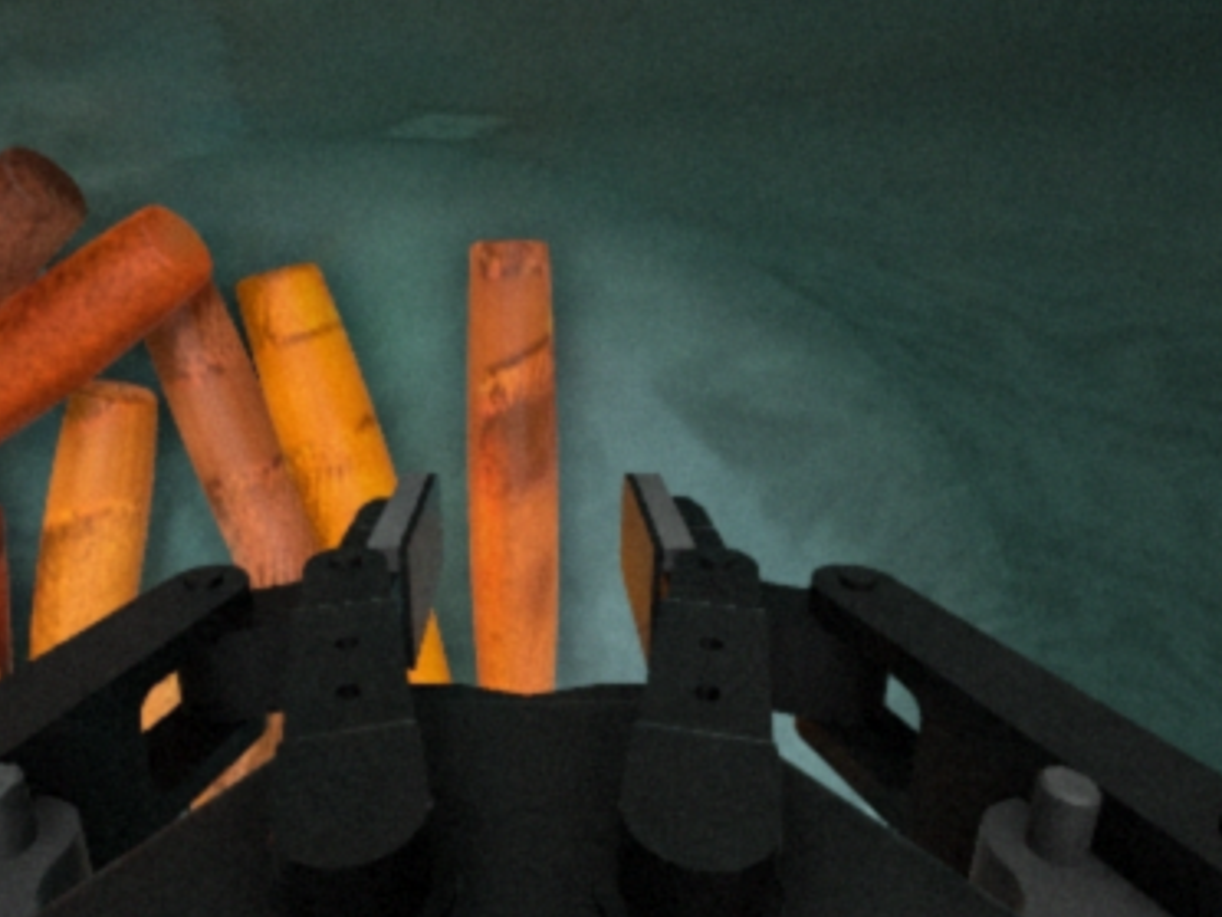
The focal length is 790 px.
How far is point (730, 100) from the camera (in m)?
0.160
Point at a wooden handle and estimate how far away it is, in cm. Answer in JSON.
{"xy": [507, 626], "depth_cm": 24.0}
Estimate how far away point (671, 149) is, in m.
0.191
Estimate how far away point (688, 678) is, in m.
0.079
